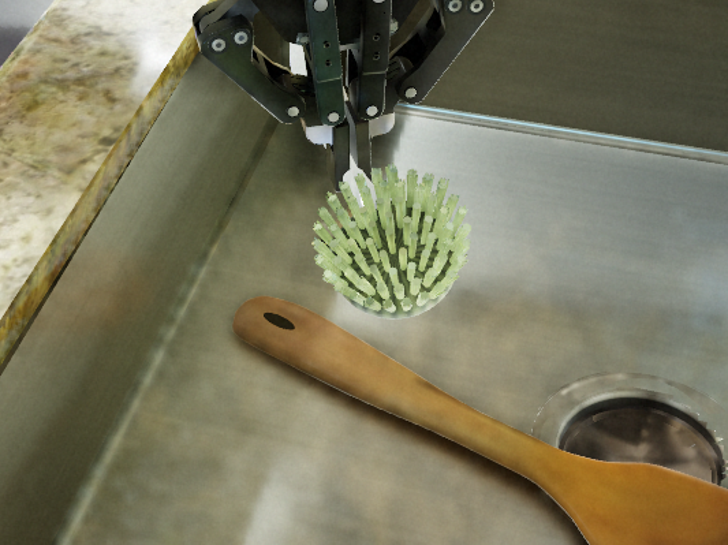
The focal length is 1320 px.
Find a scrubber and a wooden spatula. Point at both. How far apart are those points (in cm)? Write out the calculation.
Scrubber: pixel (368, 252), depth ~ 57.1 cm
Wooden spatula: pixel (277, 332), depth ~ 75.1 cm
Gap in the image plane ~ 6.0 cm
Depth gap = 75.1 - 57.1 = 18.0 cm
Straight-line distance = sqrt(gap in the image plane**2 + depth gap**2) = sqrt(6.0**2 + 18.0**2) = 19.0 cm
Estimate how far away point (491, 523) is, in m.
0.667
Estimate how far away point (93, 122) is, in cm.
65.9
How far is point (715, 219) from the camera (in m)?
0.823
